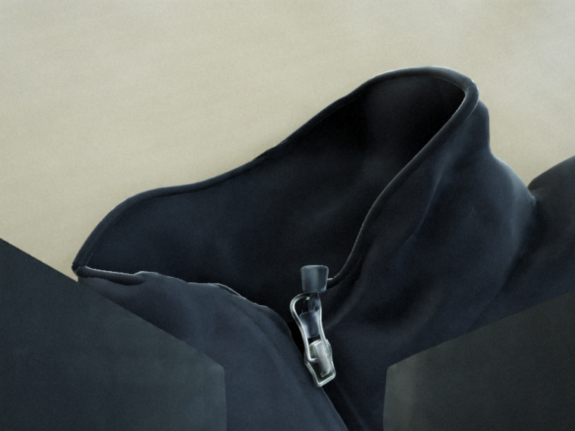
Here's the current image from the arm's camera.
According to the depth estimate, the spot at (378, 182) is 22.7 cm from the camera.
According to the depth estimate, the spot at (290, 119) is 25.2 cm from the camera.
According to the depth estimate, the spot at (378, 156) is 23.1 cm from the camera.
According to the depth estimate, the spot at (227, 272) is 19.1 cm from the camera.
